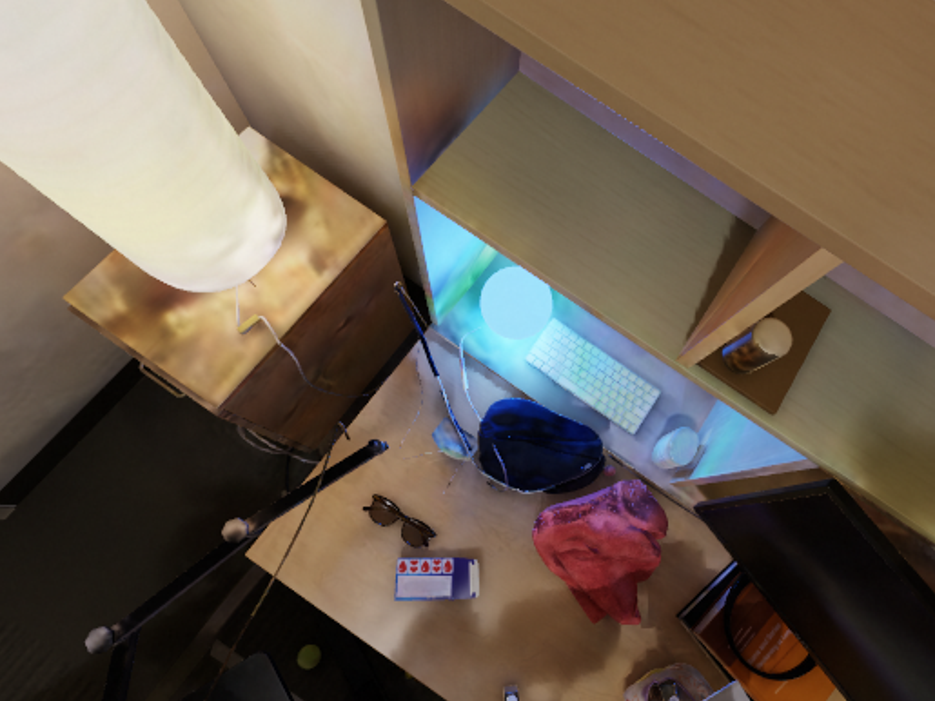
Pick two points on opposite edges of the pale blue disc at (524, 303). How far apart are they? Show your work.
Real size: about 13.7 cm
Opposite edges: (481, 303), (551, 303)
Size in the image = 551 - 481 = 70 px
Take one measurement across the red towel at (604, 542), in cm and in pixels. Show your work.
Real size: about 25.0 cm
Opposite edges: (588, 496), (633, 624)
Size in the image = sqrt((633 - 588)^2 + (624 - 496)^2) = 136 px
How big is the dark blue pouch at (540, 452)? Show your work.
Real size: about 26.3 cm
Opposite edges: (479, 426), (597, 478)
Size in the image = sqrt((597 - 479)^2 + (478 - 426)^2) = 129 px
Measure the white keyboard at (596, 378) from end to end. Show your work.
Real size: about 28.1 cm
Opposite edges: (537, 338), (647, 413)
Size in the image = sqrt((647 - 537)^2 + (413 - 338)^2) = 133 px
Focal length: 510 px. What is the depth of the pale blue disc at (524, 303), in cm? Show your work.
Distance = focal length * real size / size in the image = 510 * 13.7 / 70 = 99.8 cm
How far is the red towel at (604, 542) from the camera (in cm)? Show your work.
Distance = focal length * real size / size in the image = 510 * 25.0 / 136 = 93.8 cm
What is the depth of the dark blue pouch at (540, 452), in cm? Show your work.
Distance = focal length * real size / size in the image = 510 * 26.3 / 129 = 104.0 cm
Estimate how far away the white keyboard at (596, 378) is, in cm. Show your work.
Distance = focal length * real size / size in the image = 510 * 28.1 / 133 = 107.8 cm
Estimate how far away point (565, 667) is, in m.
0.946
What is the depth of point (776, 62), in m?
0.350
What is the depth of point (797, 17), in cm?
36.3
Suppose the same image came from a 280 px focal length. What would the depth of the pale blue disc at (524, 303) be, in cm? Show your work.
Distance = focal length * real size / size in the image = 280 * 13.7 / 70 = 54.8 cm
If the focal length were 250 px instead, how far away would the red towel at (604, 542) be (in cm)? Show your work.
Distance = focal length * real size / size in the image = 250 * 25.0 / 136 = 46.0 cm
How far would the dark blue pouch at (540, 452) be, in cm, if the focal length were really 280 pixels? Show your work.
Distance = focal length * real size / size in the image = 280 * 26.3 / 129 = 57.1 cm
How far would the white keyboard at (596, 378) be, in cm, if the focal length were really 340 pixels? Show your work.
Distance = focal length * real size / size in the image = 340 * 28.1 / 133 = 71.8 cm
